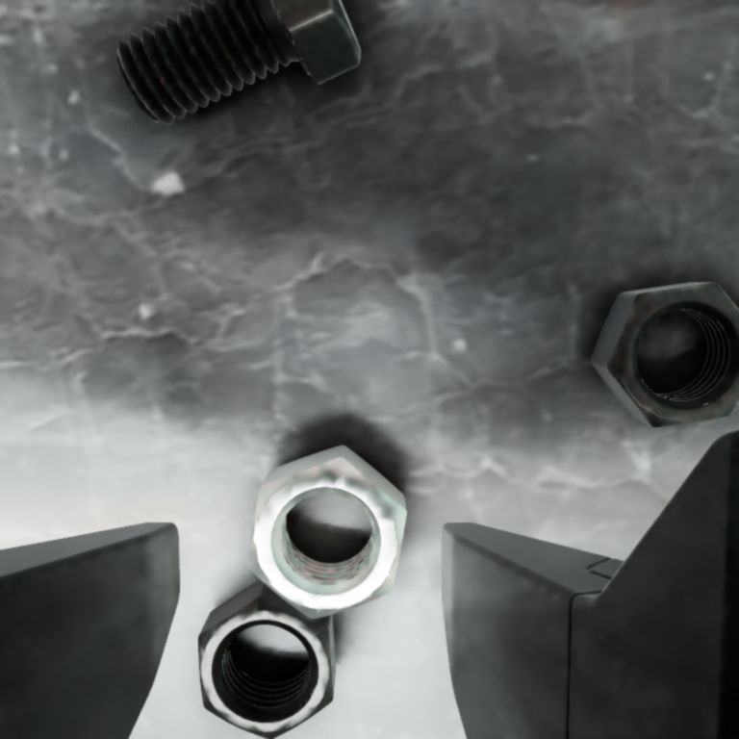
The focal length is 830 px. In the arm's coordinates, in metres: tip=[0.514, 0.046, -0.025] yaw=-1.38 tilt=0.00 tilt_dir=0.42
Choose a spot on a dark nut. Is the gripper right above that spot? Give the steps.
Dark nut: pixel (716, 381)
Where the gripper would land: (323, 508)
Gap right in the picture: about 0.061 m
Gap up in the picture: about 0.023 m
Picture right, in the arm's axes = (cos(yaw), sin(yaw)) = (cos(-1.38), sin(-1.38)) = (0.190, -0.982)
Picture up, in the arm's axes = (-sin(yaw), cos(yaw)) = (0.982, 0.190)
Move = gap right * picture right + gap up * picture up = 0.061 * (0.190, -0.982) + 0.023 * (0.982, 0.190) = (0.034, -0.056) m
New position = tip + move = (0.514, 0.046) + (0.034, -0.056) = (0.548, -0.010) m
Distance to move = sqrt(0.034^2 + (-0.056)^2) = 0.066 m
Lined up (within 0.02 m)? 0.066 >= 0.02, so no
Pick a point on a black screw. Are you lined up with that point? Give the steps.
Black screw: pixel (230, 58)
Where the gripper would land: (323, 508)
Gap right in the picture: about -0.012 m
Gap up in the picture: about 0.070 m
Picture right, in the arm's axes = (cos(yaw), sin(yaw)) = (cos(-1.38), sin(-1.38)) = (0.190, -0.982)
Picture up, in the arm's axes = (-sin(yaw), cos(yaw)) = (0.982, 0.190)
Move = gap right * picture right + gap up * picture up = -0.012 * (0.190, -0.982) + 0.070 * (0.982, 0.190) = (0.066, 0.025) m
New position = tip + move = (0.514, 0.046) + (0.066, 0.025) = (0.580, 0.071) m
Distance to move = sqrt(0.066^2 + 0.025^2) = 0.071 m
Lined up (within 0.02 m)? 0.071 >= 0.02, so no
